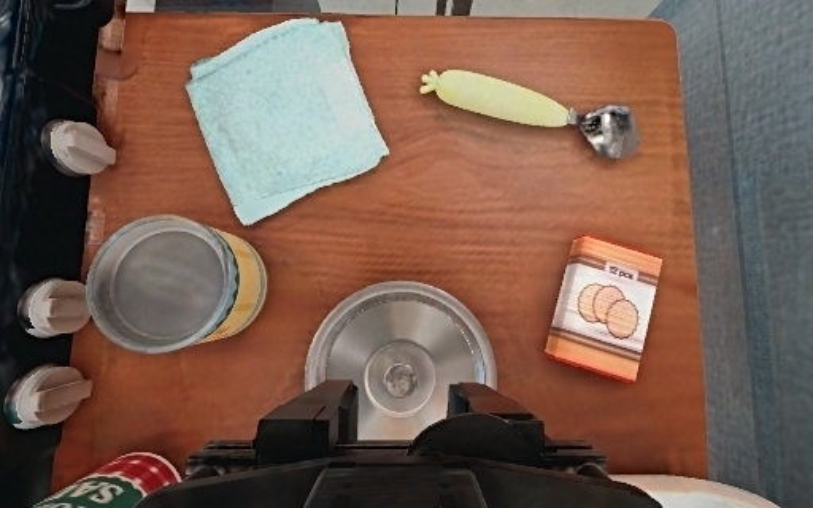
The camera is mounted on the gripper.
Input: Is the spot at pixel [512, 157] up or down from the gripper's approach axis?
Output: up
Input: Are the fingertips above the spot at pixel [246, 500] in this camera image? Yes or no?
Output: yes
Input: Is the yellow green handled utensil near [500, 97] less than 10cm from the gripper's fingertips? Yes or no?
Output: no
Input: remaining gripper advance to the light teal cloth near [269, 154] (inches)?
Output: approx. 3.1in
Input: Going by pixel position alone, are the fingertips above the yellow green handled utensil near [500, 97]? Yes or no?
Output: no
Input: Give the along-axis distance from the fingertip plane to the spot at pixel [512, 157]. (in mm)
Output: approx. 85mm
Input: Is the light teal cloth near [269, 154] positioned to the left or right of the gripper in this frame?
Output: left
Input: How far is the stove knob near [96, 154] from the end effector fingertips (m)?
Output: approx. 0.235m
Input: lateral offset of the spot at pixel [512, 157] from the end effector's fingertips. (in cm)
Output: right 7.0cm
